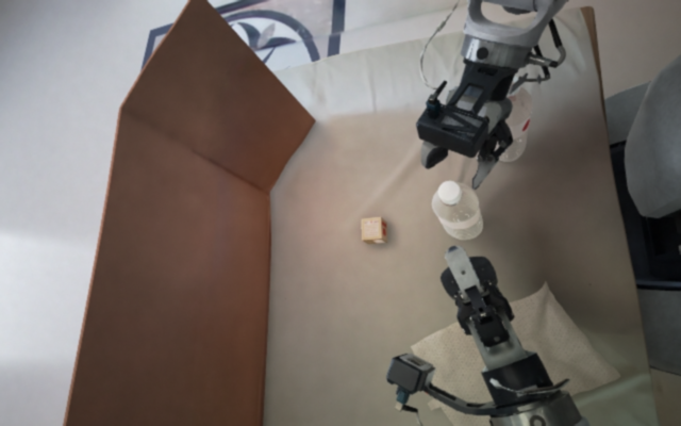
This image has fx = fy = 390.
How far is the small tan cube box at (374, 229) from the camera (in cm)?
82.5
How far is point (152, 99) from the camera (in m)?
0.612
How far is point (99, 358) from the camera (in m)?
0.499
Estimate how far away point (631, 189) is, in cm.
54.3
